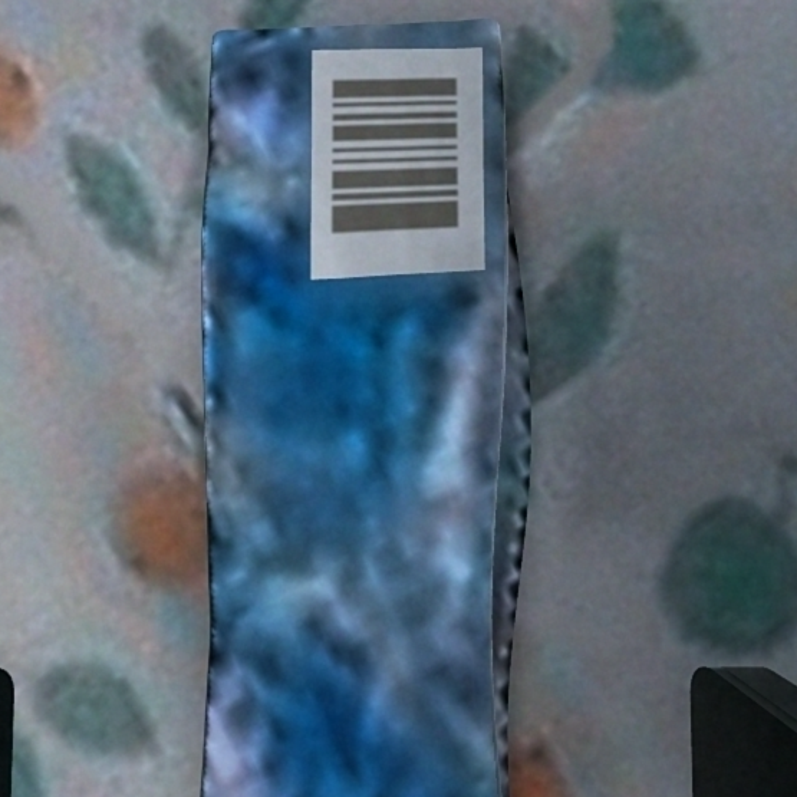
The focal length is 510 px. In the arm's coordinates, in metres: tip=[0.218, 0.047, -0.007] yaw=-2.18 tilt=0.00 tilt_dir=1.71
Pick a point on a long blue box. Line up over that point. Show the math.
Long blue box: at (316, 323)
Going straight down, the gripper lands at: (363, 673)
Error right in the image ~ -0.009 m
Error up in the image ~ 0.056 m
Image right, in the arm's axes = (cos(yaw), sin(yaw)) = (cos(-2.18), sin(-2.18)) = (-0.572, -0.820)
Image up, in the arm's axes = (-sin(yaw), cos(yaw)) = (0.820, -0.572)
Move = error right * image right + error up * image up = -0.009 * (-0.572, -0.820) + 0.056 * (0.820, -0.572) = (0.051, -0.025) m
New position = tip + move = (0.218, 0.047) + (0.051, -0.025) = (0.269, 0.022) m
Length of the move = sqrt(0.051**2 + (-0.025)**2) = 0.057 m
Lined up before the move (within 0.02 m)? 0.057 >= 0.02, so no
